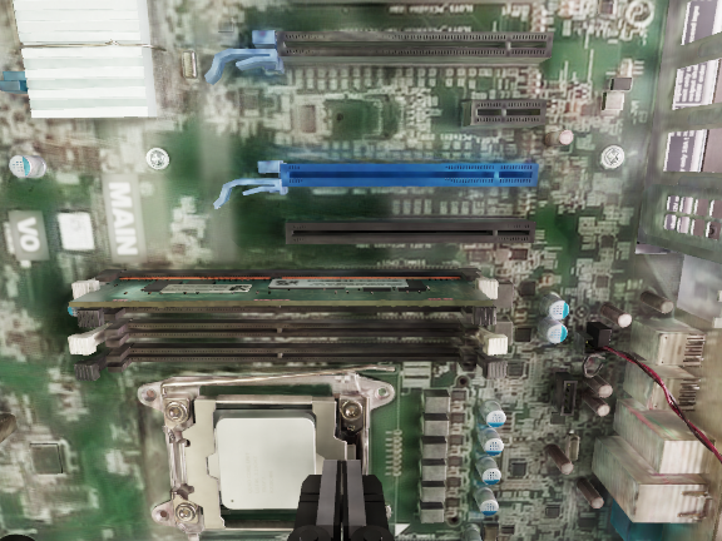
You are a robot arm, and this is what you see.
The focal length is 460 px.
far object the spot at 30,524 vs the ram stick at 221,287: the spot at 30,524
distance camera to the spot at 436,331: 18 cm
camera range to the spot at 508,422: 19 cm
